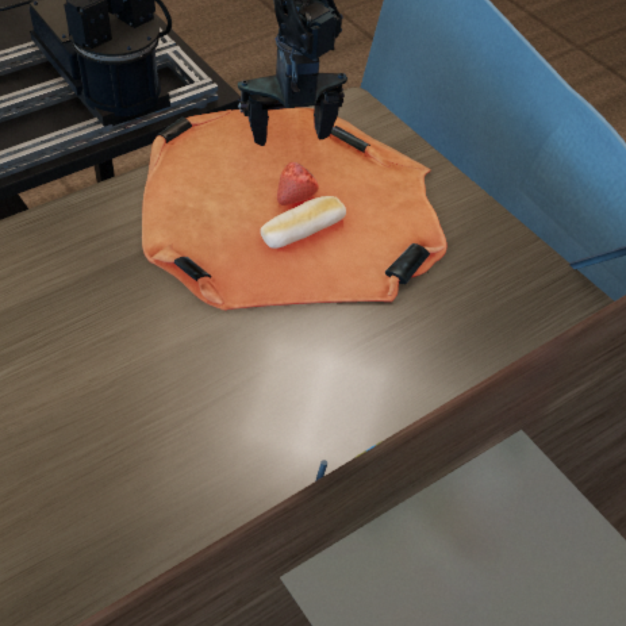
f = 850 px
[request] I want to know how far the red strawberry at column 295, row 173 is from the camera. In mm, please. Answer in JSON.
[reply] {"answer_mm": 868}
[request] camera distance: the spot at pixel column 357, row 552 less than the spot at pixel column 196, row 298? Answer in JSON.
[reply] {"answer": true}
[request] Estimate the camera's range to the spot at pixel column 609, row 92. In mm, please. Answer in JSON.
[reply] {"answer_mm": 2389}
